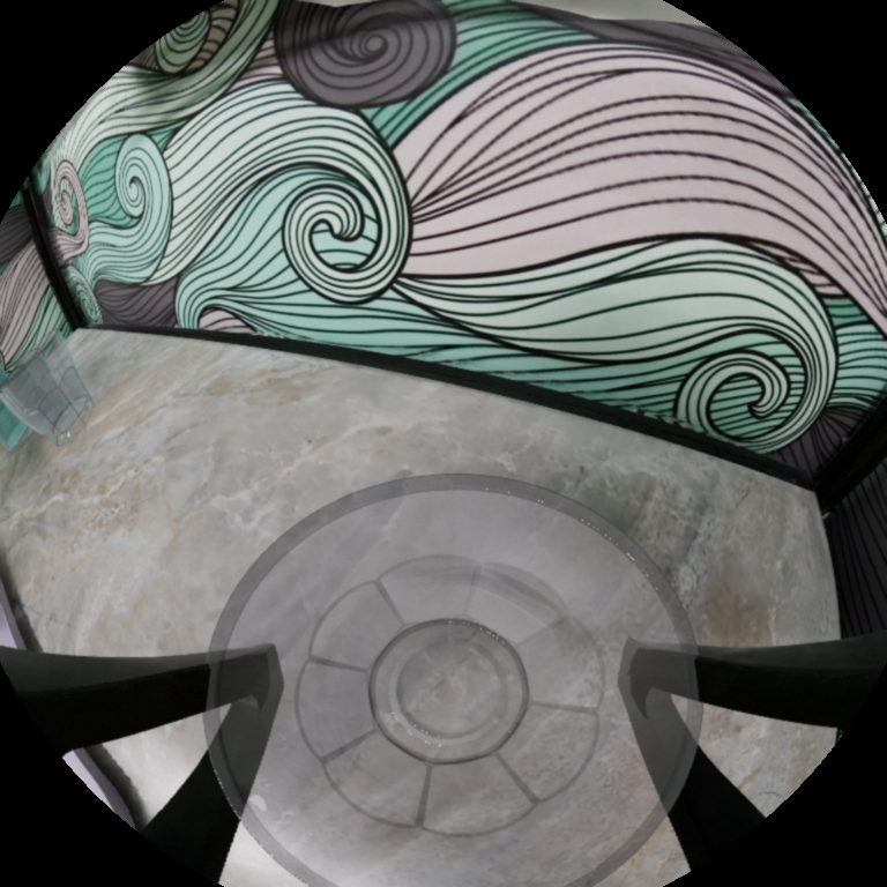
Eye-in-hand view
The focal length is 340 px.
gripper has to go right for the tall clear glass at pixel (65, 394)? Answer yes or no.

No

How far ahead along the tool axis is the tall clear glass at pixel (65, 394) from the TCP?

Approx. 10 cm

